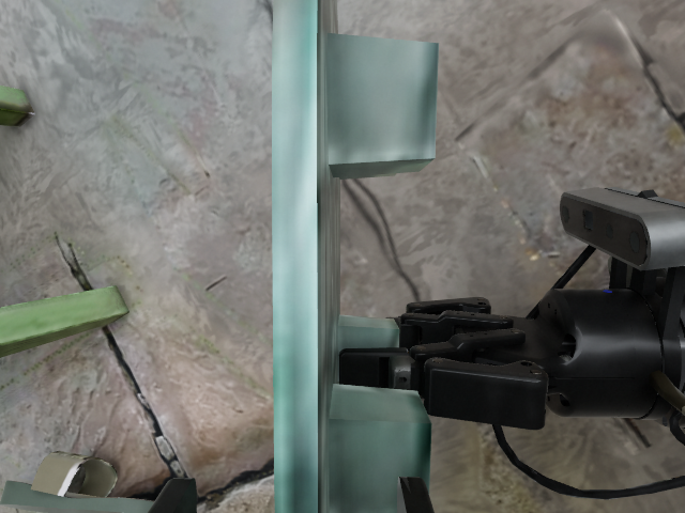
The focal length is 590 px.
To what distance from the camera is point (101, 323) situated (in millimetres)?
711

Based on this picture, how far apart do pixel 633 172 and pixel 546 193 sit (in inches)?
2.95

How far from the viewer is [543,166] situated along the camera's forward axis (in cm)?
55.2

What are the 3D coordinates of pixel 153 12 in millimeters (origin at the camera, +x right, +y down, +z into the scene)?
(-220, -284, 686)

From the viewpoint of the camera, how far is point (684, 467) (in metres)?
0.532

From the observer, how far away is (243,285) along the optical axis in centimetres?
67.6

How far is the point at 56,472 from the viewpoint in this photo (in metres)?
0.714

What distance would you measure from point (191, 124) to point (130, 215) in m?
0.140

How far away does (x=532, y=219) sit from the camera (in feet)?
1.836

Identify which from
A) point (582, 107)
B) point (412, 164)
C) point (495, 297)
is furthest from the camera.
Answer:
point (495, 297)

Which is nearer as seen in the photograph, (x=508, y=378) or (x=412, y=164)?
(x=412, y=164)

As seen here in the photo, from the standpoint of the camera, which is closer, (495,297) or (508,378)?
(508,378)

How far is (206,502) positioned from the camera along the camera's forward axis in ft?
2.364

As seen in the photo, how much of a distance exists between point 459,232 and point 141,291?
1.299ft

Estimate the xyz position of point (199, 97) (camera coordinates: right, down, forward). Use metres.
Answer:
(-0.163, -0.182, 0.674)

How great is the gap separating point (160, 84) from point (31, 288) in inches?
13.06

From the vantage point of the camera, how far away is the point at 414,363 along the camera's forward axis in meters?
0.312

